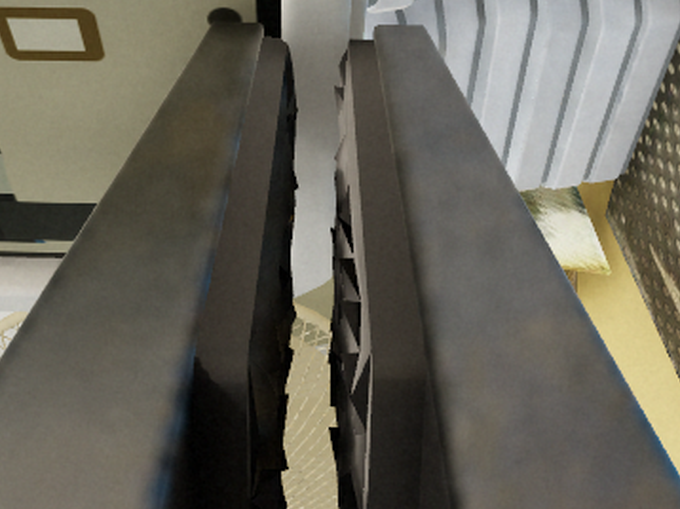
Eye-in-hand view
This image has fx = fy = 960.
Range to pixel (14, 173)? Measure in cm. 9.0 centimeters
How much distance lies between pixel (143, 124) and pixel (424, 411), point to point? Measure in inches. 2.2 inches
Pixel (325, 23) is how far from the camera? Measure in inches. 2.7 inches
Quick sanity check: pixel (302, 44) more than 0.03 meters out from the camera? yes
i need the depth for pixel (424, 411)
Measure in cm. 3.5 centimeters
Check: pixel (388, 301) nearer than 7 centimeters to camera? yes
